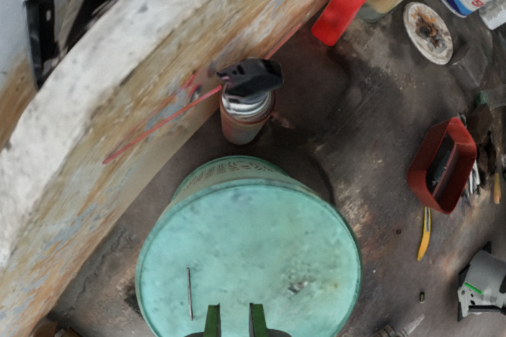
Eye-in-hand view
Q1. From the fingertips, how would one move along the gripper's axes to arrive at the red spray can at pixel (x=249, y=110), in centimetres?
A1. right by 1.6, up by 15.1, forward by 9.9

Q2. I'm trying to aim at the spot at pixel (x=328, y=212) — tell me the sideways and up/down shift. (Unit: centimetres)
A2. right by 7.3, up by 5.9

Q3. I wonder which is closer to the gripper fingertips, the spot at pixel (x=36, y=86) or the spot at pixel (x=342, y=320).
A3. spot at pixel (x=342, y=320)

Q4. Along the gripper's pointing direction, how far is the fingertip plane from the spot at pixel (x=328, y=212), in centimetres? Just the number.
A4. 4.5

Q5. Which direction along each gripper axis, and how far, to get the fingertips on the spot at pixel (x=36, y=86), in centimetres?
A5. left by 19.1, up by 17.0, forward by 4.2

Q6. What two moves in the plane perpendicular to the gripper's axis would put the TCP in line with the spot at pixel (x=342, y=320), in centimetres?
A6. right by 9.9, down by 4.7

